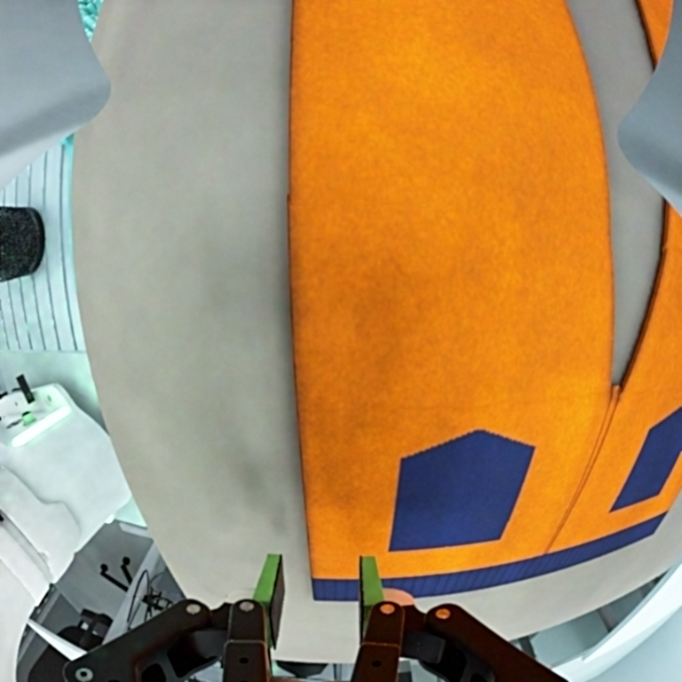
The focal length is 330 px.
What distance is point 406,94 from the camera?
0.095 meters

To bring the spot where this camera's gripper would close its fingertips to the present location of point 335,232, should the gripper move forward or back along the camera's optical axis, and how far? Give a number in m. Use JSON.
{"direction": "back", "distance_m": 0.020}

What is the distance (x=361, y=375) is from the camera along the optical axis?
0.126 m

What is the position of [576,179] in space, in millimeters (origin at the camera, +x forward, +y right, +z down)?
(101, 97, -66)

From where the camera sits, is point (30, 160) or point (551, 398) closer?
point (30, 160)

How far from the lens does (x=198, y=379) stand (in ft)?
0.436

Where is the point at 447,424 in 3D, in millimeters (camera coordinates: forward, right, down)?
(133, 45, 35)

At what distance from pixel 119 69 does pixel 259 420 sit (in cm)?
17.7

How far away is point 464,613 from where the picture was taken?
0.079 m

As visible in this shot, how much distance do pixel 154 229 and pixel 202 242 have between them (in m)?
0.024

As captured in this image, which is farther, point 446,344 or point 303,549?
point 303,549

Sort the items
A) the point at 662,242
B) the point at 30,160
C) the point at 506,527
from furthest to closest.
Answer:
the point at 506,527
the point at 662,242
the point at 30,160

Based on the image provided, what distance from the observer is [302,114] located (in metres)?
0.098

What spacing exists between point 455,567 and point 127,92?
305 millimetres

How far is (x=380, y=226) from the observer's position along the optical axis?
0.110 meters

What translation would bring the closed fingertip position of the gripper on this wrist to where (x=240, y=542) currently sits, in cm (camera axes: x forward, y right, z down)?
(3.3, -5.1, 0.7)

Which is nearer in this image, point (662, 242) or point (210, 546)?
point (662, 242)

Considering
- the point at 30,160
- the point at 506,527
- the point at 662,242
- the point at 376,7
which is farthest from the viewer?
the point at 506,527

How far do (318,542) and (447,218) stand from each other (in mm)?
164

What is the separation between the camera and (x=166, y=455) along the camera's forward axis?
14.6 centimetres

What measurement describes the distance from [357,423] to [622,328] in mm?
139

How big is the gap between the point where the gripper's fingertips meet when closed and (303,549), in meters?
0.037

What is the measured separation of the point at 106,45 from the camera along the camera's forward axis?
0.280 ft

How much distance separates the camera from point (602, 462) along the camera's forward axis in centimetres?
14.2

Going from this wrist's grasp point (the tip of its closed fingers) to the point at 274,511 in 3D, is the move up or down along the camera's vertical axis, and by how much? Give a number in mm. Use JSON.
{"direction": "up", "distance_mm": 22}

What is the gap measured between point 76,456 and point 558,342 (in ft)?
1.224

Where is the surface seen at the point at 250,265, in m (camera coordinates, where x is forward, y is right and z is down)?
(0.119, -0.034, -0.028)
